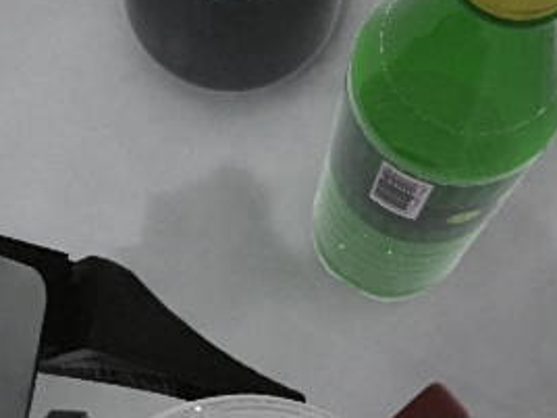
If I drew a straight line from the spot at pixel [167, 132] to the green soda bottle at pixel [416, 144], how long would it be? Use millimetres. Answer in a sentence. A string stretched from the spot at pixel [167, 132] to the green soda bottle at pixel [416, 144] would measure 201 mm.
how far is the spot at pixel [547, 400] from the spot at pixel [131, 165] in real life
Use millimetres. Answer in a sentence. The spot at pixel [131, 165] and the spot at pixel [547, 400] sit about 194 mm from each other.
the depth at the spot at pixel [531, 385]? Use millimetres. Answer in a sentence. The camera is separated from the spot at pixel [531, 385] by 461 mm.
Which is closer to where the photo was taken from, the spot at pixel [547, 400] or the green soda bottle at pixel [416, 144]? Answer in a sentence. Between the spot at pixel [547, 400] and the green soda bottle at pixel [416, 144], the one that comes first in depth is the green soda bottle at pixel [416, 144].
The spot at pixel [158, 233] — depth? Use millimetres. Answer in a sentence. The spot at pixel [158, 233] lies at roughly 473 mm from the camera.
